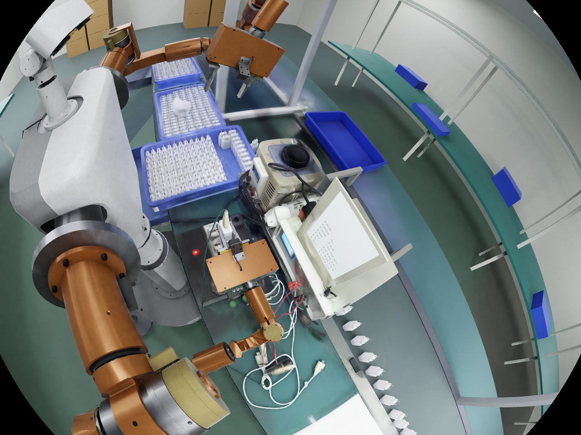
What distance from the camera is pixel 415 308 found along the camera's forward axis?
2.872 feet

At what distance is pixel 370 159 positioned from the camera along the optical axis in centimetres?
126.5

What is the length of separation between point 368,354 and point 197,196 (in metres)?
0.902

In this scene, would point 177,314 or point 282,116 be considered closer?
point 177,314

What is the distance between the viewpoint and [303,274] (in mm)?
585

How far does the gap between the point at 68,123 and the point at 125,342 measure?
0.963ft

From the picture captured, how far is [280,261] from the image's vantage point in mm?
682

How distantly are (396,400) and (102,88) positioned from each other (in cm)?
121.9

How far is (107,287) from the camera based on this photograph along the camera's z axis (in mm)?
178

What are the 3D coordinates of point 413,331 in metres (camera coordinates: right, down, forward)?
(0.568, 0.528, 0.820)

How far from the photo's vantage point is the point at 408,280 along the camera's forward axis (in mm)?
935

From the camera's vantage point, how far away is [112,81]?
0.257 m

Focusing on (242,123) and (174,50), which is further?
(242,123)

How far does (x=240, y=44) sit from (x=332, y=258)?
1.667ft

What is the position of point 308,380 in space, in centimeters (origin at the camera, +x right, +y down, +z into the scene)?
(6.4, 56.8, 62.1)

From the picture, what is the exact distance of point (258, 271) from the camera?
1.639 feet

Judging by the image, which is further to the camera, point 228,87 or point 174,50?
point 228,87
